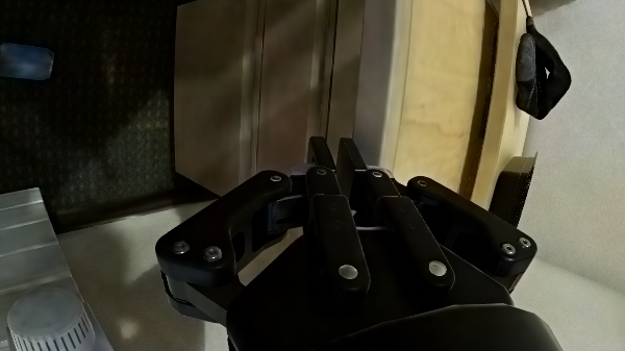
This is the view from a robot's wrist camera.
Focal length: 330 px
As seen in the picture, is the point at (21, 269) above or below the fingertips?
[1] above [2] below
2
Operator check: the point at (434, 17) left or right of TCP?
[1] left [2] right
2
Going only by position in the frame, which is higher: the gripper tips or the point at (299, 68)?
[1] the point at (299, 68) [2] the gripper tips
1
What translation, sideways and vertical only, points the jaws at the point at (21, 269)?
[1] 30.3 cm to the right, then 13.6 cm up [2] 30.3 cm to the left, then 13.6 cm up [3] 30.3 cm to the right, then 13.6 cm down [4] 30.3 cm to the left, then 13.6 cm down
4
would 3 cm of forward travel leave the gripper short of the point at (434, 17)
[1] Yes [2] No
1
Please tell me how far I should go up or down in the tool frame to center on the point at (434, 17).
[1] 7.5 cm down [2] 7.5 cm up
2
